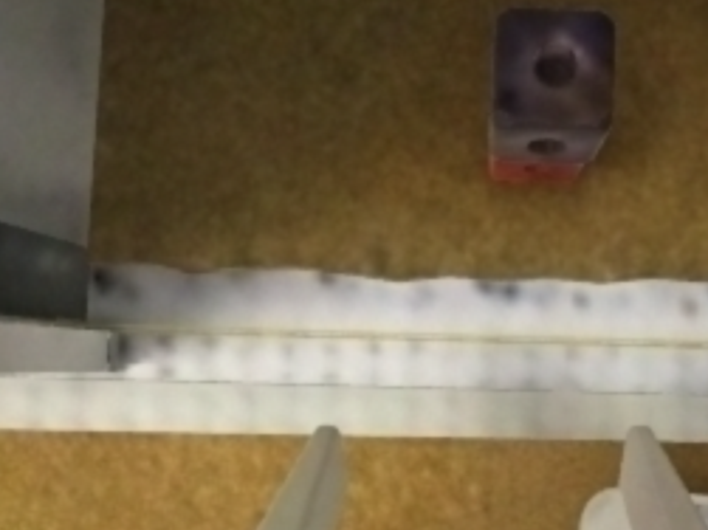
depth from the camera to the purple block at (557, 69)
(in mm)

It's roughly 170 mm from the lens.

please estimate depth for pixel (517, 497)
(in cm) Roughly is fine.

42 cm from the camera.

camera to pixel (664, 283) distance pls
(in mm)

Around 210 mm.

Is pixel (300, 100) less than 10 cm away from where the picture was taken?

No

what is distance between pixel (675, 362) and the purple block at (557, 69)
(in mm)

Roughly 118 mm.

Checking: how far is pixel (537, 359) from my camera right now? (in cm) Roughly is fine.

Approximately 22 cm.

